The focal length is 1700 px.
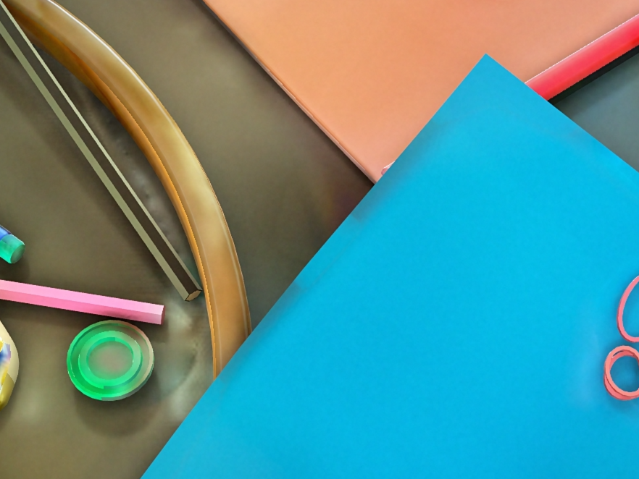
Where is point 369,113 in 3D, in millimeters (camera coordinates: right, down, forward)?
(20, -50, 683)

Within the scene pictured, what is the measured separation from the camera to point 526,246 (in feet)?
2.016

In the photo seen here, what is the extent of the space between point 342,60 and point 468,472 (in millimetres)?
193

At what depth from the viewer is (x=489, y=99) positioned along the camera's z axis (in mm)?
624

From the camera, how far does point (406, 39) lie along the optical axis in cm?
70.2

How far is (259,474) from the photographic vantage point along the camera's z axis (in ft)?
1.865

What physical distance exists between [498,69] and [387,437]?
0.473ft

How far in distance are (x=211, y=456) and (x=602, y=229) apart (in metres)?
0.169

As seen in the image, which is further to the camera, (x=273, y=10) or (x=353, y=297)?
(x=273, y=10)

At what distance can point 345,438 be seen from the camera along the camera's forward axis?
0.581 m

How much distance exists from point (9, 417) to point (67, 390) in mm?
22

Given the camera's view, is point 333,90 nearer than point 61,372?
No

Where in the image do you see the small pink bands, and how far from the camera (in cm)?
(613,388), 60.3 cm

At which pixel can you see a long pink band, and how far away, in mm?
[620, 307], 613 mm

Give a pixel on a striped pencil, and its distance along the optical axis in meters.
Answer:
(47,90), 0.649 meters

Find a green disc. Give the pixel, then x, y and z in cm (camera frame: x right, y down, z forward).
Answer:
(119, 349), at (-7.1, 3.9, 60.6)

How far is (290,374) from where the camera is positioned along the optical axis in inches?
22.91

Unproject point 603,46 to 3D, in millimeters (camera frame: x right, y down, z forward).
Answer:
(116, -79, 695)

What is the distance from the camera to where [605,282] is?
0.618m

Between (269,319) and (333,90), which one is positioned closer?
(269,319)

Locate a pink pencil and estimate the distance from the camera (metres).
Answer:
(39, 294), 0.617 metres

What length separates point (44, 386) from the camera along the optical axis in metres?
0.607
